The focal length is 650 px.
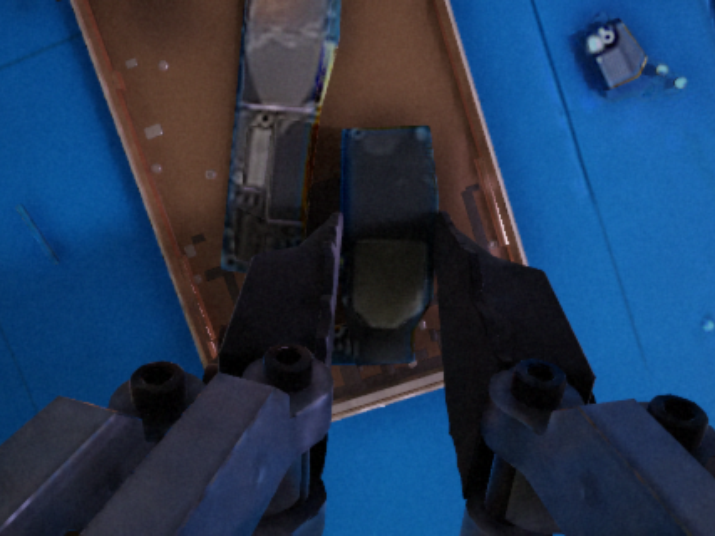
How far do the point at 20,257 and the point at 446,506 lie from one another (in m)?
0.12

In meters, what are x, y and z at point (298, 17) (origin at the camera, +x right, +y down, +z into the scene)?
(-0.012, -0.052, 0.134)

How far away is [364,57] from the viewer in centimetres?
14.0

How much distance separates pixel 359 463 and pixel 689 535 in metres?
0.12

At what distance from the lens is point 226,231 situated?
141 mm

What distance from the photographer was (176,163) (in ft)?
0.47

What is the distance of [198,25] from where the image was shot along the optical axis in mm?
139

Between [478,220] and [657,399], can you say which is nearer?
[657,399]

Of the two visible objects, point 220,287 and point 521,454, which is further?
point 220,287

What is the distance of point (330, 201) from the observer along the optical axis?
144 mm

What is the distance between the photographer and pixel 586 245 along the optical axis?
14.8cm

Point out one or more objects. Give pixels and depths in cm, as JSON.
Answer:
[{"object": "black speaker module", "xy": [402, 231], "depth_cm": 13.0}]

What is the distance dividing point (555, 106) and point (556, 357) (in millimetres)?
83

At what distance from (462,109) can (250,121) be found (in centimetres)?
4.6

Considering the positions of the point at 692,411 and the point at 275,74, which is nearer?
the point at 692,411

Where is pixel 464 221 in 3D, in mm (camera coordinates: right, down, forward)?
(24, -10, 144)

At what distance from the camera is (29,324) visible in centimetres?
15.0

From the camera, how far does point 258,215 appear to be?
5.55 inches
